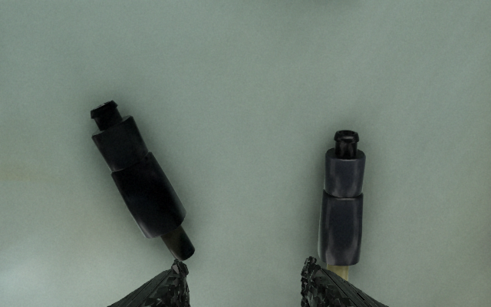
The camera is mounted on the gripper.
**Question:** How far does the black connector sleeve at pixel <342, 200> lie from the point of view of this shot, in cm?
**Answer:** around 16.4 cm

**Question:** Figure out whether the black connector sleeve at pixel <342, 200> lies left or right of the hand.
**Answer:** right

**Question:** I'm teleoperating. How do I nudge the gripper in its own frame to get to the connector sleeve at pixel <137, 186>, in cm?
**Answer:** left: 4.0 cm, up: 0.6 cm, forward: 5.2 cm

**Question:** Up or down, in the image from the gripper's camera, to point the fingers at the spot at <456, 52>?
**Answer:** up

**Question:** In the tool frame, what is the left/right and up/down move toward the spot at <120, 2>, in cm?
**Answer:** left: 4.4 cm, up: 6.9 cm

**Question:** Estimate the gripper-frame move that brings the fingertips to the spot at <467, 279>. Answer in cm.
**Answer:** right: 9.7 cm, down: 4.6 cm, forward: 6.9 cm

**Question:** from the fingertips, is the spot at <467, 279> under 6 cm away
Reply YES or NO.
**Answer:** NO

